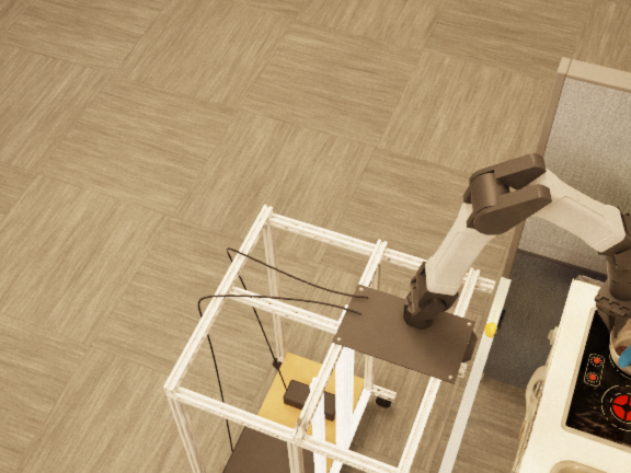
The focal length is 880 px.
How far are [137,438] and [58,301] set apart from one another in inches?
20.36

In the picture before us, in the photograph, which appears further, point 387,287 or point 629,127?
point 387,287

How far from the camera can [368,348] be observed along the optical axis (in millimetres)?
1660

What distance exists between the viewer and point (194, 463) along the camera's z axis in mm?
1925

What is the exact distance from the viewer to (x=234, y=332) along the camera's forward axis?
2.51 metres

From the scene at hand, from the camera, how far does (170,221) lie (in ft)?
9.04

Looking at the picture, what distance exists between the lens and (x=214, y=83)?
3.12 m

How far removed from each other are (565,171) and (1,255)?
1734mm

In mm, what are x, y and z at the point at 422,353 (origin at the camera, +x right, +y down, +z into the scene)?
(199, 217, 1652)

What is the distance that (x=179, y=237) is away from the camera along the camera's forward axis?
2.72m

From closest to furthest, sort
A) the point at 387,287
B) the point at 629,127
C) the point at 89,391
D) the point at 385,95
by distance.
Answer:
1. the point at 629,127
2. the point at 89,391
3. the point at 387,287
4. the point at 385,95

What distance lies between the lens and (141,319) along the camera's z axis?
2.55 m

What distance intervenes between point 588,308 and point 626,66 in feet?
5.43

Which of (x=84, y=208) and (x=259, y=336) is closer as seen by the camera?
(x=259, y=336)

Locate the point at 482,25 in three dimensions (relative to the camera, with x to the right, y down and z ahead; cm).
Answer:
(61.3, -77.5, 326.7)

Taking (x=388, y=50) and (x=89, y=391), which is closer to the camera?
(x=89, y=391)

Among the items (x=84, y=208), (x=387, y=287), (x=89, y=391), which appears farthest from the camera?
(x=84, y=208)

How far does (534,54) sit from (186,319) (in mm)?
1581

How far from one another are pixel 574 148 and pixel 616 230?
1.111ft

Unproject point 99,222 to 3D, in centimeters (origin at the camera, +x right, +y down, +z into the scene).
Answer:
(-67.9, -4.3, 276.0)

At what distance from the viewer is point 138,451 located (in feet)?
7.56

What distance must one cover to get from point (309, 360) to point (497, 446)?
0.53 metres

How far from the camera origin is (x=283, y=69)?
3.15 m
